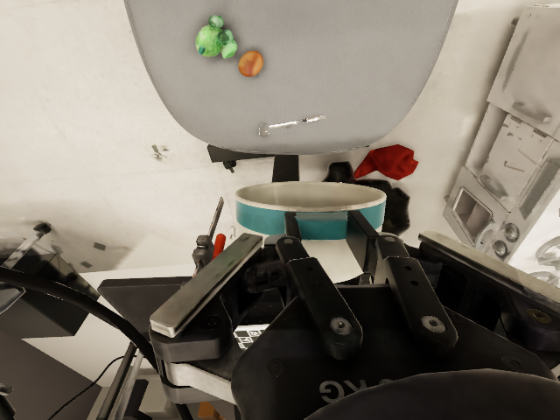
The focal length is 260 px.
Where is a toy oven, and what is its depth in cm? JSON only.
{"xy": [479, 210], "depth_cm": 96.5}
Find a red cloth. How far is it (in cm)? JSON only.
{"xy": [391, 164], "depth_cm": 110.1}
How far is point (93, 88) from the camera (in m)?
0.996
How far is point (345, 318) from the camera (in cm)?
7.5
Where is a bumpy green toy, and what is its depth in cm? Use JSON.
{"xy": [216, 38], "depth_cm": 38.3}
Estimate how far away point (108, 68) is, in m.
0.949
